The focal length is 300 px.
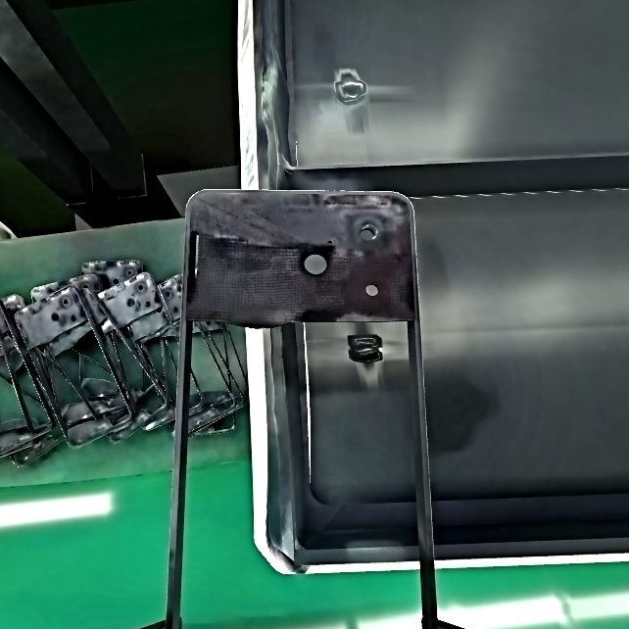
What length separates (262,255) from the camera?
10.6 cm

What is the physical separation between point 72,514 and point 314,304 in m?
0.438

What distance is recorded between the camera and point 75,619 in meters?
0.249

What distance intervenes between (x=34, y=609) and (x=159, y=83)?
170.2 cm

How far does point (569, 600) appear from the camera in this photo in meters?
0.295

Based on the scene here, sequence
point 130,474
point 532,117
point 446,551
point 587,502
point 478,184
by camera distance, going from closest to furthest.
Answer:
point 446,551
point 587,502
point 478,184
point 532,117
point 130,474

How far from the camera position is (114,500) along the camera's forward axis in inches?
11.88

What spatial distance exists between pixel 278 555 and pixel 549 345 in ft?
0.617

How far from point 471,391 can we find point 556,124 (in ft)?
0.548

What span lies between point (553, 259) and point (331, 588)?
0.388 metres

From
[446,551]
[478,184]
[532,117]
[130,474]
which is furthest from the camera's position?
[130,474]

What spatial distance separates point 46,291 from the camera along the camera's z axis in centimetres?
35.3

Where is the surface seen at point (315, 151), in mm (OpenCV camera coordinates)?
(-2, -83, 209)

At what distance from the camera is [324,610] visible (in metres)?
0.272

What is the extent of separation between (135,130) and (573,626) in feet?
5.931

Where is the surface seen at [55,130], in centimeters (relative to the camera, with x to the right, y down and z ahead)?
(-40.4, -25.2, 52.7)

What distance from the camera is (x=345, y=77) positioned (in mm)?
227

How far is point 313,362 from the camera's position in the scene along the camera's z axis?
16.5 centimetres

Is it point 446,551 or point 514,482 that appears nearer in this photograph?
point 446,551

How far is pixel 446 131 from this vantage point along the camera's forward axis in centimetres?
21.8

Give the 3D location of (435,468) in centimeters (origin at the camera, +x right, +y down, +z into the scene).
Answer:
(6.5, 9.0, 14.9)

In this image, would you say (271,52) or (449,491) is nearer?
(449,491)
